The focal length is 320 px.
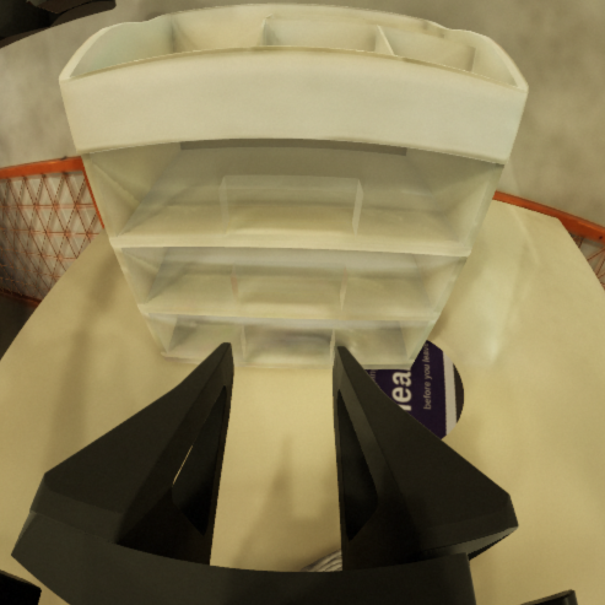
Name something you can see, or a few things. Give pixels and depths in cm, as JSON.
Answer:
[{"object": "white drawer organizer", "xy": [277, 242], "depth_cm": 17.7}]

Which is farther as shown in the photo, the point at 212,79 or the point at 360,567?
the point at 212,79

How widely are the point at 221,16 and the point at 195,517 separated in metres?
0.316

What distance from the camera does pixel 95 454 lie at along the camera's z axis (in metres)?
0.046

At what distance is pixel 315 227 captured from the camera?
186mm

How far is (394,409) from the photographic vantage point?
2.72 inches

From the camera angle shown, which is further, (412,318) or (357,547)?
(412,318)

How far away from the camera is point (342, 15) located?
0.187 m

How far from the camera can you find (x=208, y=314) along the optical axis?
0.734 feet

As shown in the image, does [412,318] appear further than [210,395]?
Yes

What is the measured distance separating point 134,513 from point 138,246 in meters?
0.171

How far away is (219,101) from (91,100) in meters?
0.064

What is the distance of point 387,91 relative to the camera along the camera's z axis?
114 millimetres

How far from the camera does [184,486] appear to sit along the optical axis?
0.082 metres

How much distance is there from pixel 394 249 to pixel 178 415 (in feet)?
0.501

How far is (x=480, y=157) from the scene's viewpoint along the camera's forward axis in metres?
0.134

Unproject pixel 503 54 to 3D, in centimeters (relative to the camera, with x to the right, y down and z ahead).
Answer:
(10.9, -12.9, 11.2)

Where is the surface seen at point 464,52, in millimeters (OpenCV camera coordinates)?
(98, -146, 134)
